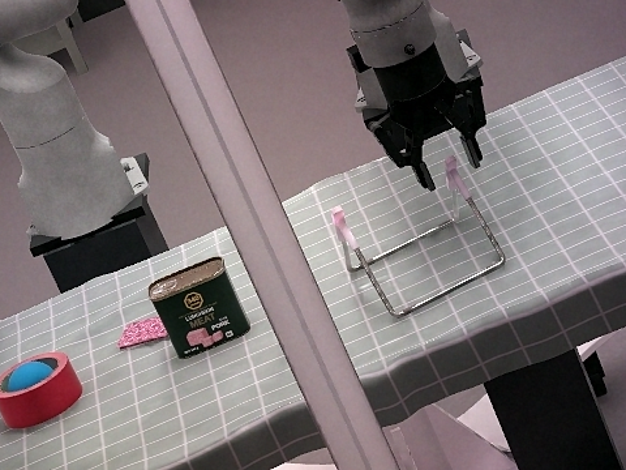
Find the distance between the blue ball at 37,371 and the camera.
The image puts the blue ball at 37,371 at a depth of 2.76 m.
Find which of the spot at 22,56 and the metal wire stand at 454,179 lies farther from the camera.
Ranking the spot at 22,56 and the metal wire stand at 454,179 by depth, the farther comes out as the spot at 22,56.
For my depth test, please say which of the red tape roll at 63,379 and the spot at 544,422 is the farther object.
Of the two, the red tape roll at 63,379 and the spot at 544,422, the farther is the spot at 544,422.
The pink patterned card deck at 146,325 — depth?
Measured from the camera, the pink patterned card deck at 146,325 is 2.87 m away.
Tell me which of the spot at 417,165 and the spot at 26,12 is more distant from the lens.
Of the spot at 417,165 and the spot at 26,12, the camera is farther from the spot at 26,12.
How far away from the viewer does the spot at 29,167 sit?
Along the camera's viewing axis, the spot at 29,167 is 3.22 m out.
